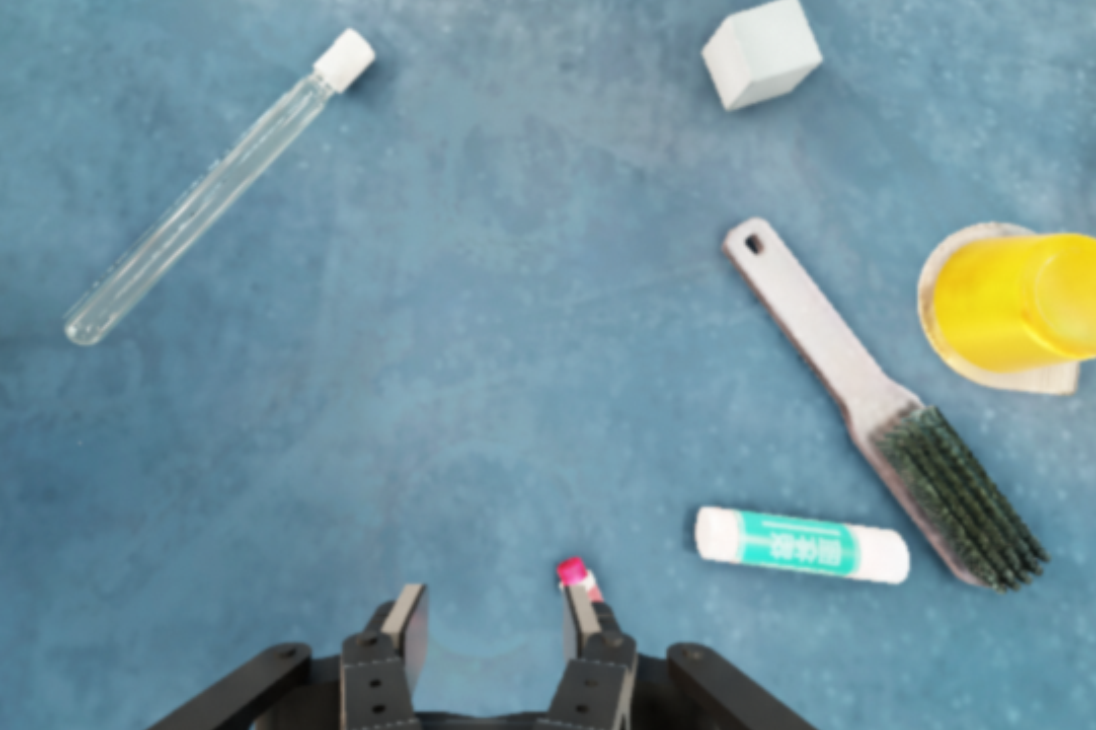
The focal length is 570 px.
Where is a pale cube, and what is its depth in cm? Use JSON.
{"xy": [772, 41], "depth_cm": 28.3}
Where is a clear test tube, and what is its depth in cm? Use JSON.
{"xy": [209, 203], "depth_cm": 29.2}
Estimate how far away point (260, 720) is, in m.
0.13
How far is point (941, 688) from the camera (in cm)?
28.5
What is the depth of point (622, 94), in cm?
31.6
